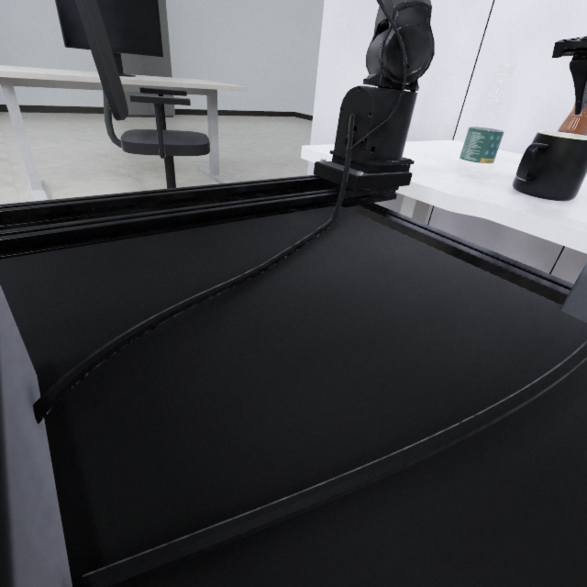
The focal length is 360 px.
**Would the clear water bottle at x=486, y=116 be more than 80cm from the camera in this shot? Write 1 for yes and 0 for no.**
0

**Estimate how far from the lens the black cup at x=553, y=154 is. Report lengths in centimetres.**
53.4cm from the camera.

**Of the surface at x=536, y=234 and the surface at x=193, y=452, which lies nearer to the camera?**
The closer one is the surface at x=193, y=452.

